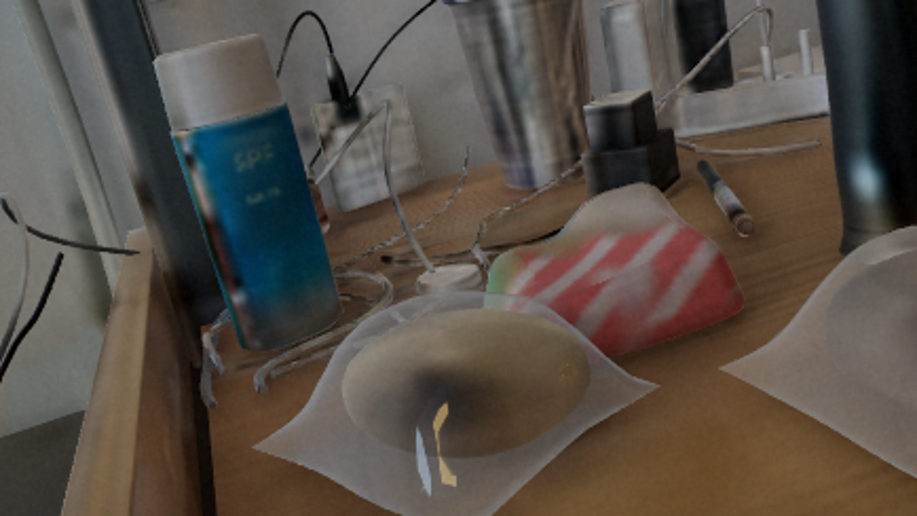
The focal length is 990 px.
Input: how far the blue sunscreen bottle located at [254, 259] from the red striped packet located at [618, 252]
Roughly is fine.
Output: approx. 15 cm
Input: Which sits further from the lens, the steel cup located at [533, 119] or the blue sunscreen bottle located at [254, 259]?
Output: the steel cup
Input: Looking at the picture, what's the actual width of the blue sunscreen bottle located at [254, 259]? Roughly is fine.
Output: approx. 5 cm
Input: The blue sunscreen bottle located at [254, 259] length? Roughly is fine.
Output: approx. 9 cm
Input: Who's farther from the camera here, the red striped packet located at [618, 252] or the wrapped bun located at [448, 381]?
Output: the red striped packet
